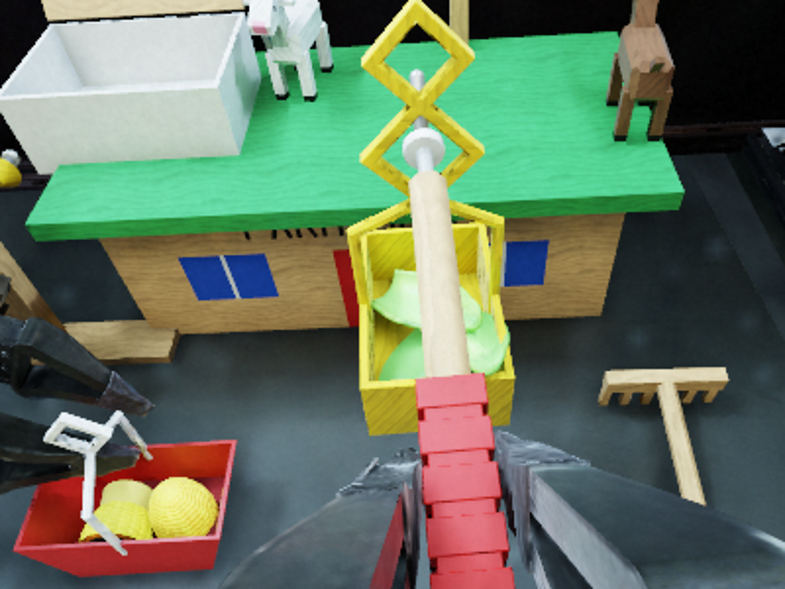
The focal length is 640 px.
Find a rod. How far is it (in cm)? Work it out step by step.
Position in the image: (454, 407)
Edges: (422, 481), (498, 475)
Size in pixels = sqrt((498 - 422)^2 + (481 - 475)^2) = 76 px
Physical size ≈ 1.6 cm
Depth = focal length * physical size / size in pixels = 640 * 1.6 / 76 = 13.5 cm
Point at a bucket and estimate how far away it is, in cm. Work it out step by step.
Position in the image: (38, 536)
Edges: (109, 575), (143, 439)
Size in pixels = sqrt((143 - 109)^2 + (575 - 439)^2) = 140 px
Physical size ≈ 8.1 cm
Depth = focal length * physical size / size in pixels = 640 * 8.1 / 140 = 37.0 cm
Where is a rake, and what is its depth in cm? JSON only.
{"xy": [628, 379], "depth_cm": 41.0}
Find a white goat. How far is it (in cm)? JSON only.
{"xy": [291, 16], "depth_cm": 38.5}
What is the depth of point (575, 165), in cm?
35.6
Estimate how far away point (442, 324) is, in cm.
15.7
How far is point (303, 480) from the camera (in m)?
0.415
